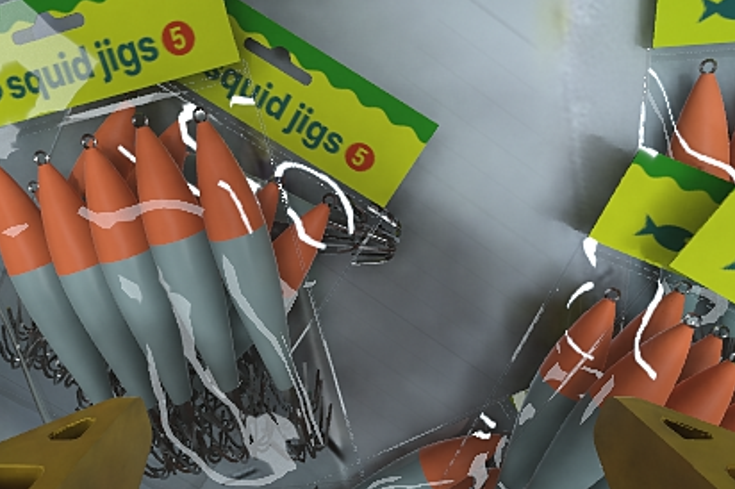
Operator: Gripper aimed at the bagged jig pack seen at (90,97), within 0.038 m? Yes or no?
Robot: no
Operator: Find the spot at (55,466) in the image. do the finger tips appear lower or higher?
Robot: higher
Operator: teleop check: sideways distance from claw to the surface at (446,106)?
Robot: right: 0.028 m
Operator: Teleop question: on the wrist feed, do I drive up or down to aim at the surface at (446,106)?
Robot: up
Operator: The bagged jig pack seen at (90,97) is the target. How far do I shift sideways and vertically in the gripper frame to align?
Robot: left: 0.074 m; up: 0.049 m
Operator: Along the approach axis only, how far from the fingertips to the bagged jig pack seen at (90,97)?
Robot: 0.059 m
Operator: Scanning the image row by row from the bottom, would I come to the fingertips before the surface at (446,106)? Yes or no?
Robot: yes
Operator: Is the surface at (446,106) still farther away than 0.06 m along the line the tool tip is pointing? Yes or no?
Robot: yes
